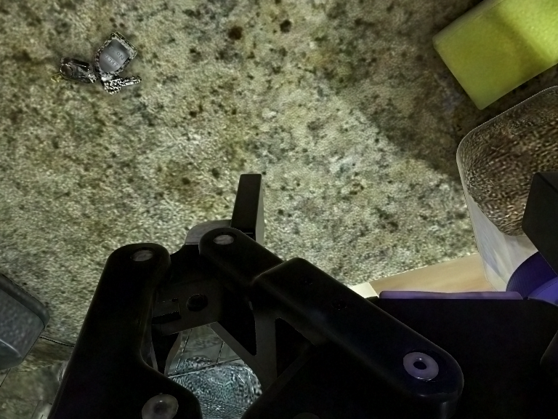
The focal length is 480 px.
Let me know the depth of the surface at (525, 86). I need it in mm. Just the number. 389
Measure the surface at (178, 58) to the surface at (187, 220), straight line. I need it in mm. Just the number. 199
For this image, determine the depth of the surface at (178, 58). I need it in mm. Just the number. 407
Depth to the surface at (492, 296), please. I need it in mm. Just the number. 99
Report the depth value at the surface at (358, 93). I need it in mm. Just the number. 410
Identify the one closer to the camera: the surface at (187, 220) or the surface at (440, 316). surface at (440, 316)
